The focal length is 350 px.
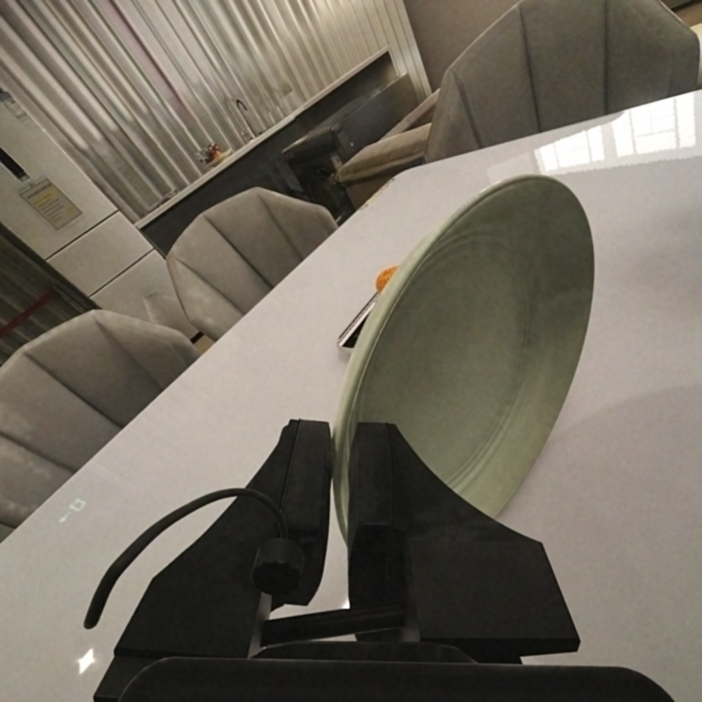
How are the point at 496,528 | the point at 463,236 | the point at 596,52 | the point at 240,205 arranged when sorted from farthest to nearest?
the point at 240,205 > the point at 596,52 > the point at 463,236 > the point at 496,528

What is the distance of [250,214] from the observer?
3.225ft

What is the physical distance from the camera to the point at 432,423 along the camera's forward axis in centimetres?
18.0

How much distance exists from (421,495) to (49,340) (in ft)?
3.332

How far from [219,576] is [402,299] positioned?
105mm

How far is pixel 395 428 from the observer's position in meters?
0.115

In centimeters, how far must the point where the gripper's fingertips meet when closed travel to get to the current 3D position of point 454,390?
8.4

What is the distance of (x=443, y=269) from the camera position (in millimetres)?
147

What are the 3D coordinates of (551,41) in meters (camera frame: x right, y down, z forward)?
(0.419, -0.647, 0.735)

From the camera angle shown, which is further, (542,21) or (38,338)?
(38,338)

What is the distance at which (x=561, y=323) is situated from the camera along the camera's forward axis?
0.704 feet

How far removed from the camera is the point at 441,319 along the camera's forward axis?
15.8 centimetres

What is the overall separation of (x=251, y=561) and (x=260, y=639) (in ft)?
0.052

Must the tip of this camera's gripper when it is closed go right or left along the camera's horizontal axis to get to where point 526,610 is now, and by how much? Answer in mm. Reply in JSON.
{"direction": "right", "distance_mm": 30}

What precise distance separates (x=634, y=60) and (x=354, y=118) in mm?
1284

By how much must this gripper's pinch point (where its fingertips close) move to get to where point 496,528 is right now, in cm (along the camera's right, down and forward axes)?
(3.1, 0.0, -5.7)

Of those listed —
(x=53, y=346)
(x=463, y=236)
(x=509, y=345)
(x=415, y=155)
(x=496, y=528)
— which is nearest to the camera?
(x=496, y=528)

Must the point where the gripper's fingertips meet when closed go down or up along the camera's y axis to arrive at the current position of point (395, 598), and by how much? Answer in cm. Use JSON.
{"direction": "down", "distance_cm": 1.7}

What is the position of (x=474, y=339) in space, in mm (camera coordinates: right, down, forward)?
(63, -6, 180)

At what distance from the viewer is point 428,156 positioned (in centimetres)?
81.1

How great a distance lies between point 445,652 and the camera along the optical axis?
29 mm

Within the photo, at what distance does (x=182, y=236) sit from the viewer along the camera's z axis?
936 mm

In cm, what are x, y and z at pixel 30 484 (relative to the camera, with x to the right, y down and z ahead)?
(-64.1, 26.7, 70.3)

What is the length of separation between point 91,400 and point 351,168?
1322 mm

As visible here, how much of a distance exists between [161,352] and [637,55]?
3.709 ft

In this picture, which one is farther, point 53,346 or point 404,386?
point 53,346
